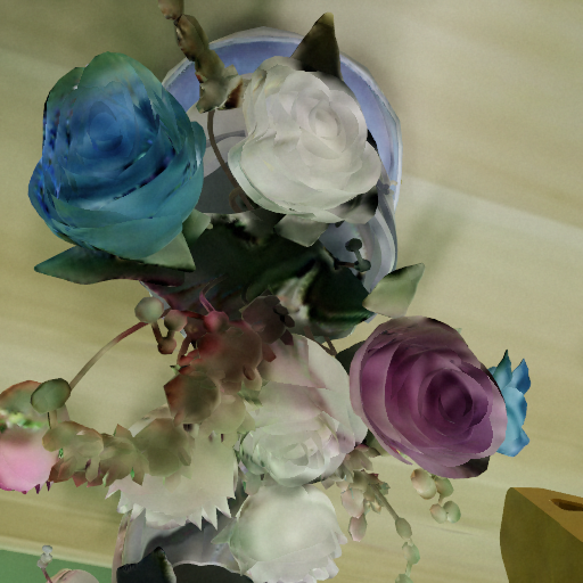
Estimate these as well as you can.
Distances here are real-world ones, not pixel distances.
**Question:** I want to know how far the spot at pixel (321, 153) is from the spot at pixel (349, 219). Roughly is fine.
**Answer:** 0.02 metres.

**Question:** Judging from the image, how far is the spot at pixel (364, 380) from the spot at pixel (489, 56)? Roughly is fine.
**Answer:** 0.17 metres.

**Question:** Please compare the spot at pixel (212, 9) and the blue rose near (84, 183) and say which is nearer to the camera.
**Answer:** The blue rose near (84, 183).

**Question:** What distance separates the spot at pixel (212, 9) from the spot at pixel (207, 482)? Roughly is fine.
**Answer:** 0.18 metres.

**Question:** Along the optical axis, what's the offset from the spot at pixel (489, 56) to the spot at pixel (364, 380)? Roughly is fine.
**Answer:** -0.10 metres.

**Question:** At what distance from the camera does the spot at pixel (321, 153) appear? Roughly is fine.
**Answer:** 0.15 metres.

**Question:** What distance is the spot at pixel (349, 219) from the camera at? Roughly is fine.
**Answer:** 0.16 metres.

